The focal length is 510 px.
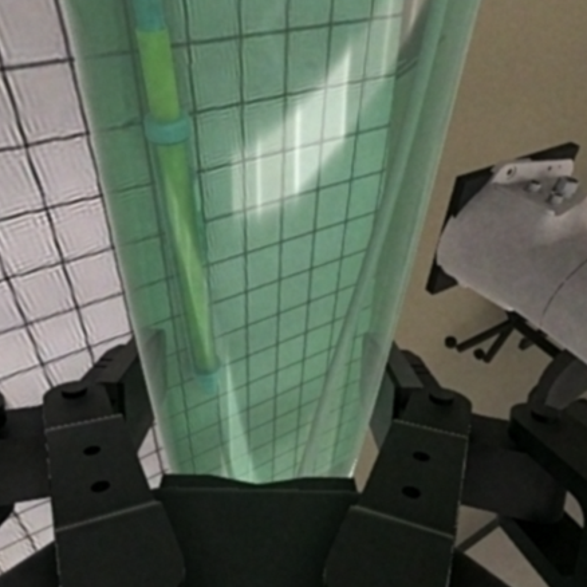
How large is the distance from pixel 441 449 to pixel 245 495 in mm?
31

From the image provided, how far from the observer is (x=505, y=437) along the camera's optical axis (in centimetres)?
10.5

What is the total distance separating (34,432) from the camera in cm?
9.8

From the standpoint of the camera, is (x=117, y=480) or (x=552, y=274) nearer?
(x=117, y=480)

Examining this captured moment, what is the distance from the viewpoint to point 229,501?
3.01 inches

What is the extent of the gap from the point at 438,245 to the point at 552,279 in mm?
134

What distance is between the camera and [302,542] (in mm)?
70

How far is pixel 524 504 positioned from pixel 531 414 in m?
0.017

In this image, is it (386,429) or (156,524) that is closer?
(156,524)

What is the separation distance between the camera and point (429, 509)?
0.068 m

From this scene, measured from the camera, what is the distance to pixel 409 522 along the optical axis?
66 mm

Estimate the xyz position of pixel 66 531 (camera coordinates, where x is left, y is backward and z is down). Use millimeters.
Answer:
(26, -58, 27)

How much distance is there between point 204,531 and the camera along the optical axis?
2.78 inches

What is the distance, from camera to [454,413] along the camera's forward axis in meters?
0.103

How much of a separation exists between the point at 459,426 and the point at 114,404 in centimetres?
7.0

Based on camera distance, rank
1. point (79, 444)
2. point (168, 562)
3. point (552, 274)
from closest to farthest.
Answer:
point (168, 562), point (79, 444), point (552, 274)

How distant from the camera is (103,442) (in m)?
0.079

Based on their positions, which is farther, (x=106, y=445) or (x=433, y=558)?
(x=106, y=445)

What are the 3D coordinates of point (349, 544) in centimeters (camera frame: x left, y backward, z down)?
(-0.6, -5.8, 2.8)

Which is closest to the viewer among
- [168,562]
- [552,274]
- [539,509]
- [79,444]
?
[168,562]

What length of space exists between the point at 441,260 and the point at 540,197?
130 millimetres

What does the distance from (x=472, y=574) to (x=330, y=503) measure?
2.0 cm

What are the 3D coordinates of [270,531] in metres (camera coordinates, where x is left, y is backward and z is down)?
(0.003, -0.071, 0.032)
